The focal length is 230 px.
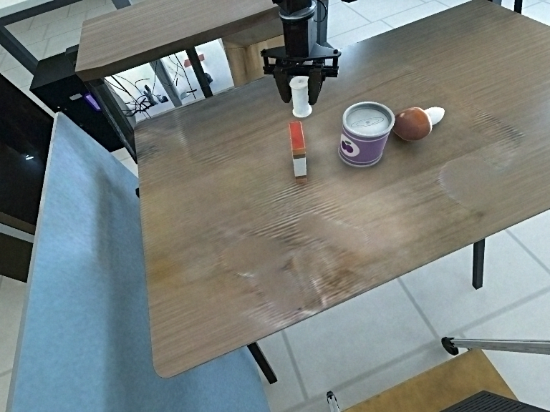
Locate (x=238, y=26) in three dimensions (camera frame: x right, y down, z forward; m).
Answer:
(-0.055, -0.269, 0.346)

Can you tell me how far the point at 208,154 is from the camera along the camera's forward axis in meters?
0.39

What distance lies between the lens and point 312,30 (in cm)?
27.2

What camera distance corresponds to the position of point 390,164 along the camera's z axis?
331 mm

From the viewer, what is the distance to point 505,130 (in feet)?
1.09

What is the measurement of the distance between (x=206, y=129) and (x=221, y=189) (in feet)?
0.47

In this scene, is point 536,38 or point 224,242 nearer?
point 224,242

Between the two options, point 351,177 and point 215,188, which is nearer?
point 351,177

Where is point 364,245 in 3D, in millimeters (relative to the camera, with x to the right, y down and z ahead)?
(108, 48, 279)

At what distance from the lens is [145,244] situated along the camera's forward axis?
323 mm

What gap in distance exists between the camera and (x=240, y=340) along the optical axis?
24.9cm

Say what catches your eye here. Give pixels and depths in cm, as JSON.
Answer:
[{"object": "white spool", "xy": [300, 105], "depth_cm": 33.6}, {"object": "round can", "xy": [366, 125], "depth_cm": 30.0}, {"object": "mushroom", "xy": [407, 124], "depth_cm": 31.9}]

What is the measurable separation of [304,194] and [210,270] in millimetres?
161

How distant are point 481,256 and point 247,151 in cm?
90.8

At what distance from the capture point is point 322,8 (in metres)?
1.58

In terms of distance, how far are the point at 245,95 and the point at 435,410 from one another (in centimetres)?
89.5

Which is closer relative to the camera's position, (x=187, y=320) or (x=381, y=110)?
(x=187, y=320)

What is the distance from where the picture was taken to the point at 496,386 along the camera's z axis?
60.1 cm
